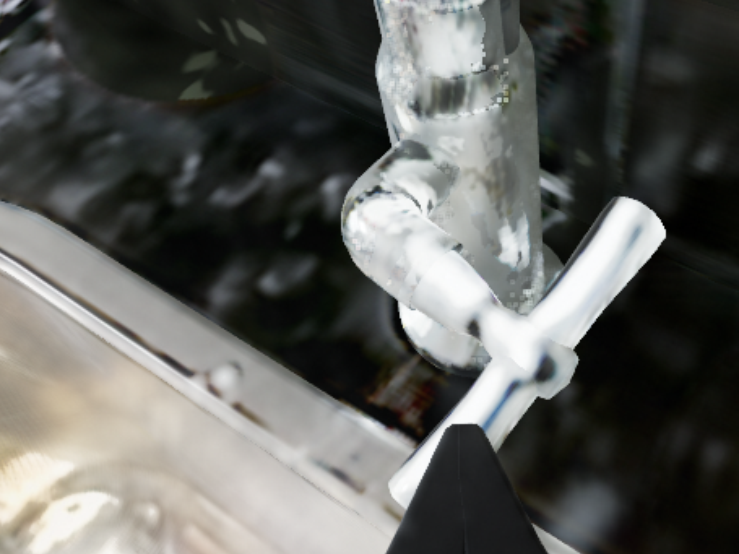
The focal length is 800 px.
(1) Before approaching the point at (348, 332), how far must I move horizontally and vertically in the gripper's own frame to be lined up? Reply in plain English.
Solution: The in-plane displacement from the gripper axis to the point at (348, 332) amounts to 2.8 centimeters to the left and 4.0 centimeters down.
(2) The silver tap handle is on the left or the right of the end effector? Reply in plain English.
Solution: The silver tap handle lies to the gripper's right.
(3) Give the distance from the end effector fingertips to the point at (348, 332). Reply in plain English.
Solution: The point at (348, 332) lies roughly 9.6 centimeters from the fingertips.
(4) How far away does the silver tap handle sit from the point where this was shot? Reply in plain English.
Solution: Measured from the camera, the silver tap handle is 12.0 centimeters away.
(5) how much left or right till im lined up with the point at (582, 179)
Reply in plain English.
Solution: The off-center distance of the point at (582, 179) from the gripper centerline is 3.1 centimeters to the right.
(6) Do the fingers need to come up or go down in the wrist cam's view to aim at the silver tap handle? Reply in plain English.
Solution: In this camera frame, the fingers aim at the silver tap handle once they move up.
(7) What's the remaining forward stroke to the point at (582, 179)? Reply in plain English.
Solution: Moving straight along its axis, the tool tip reaches the level of the point at (582, 179) after 10.3 centimeters.
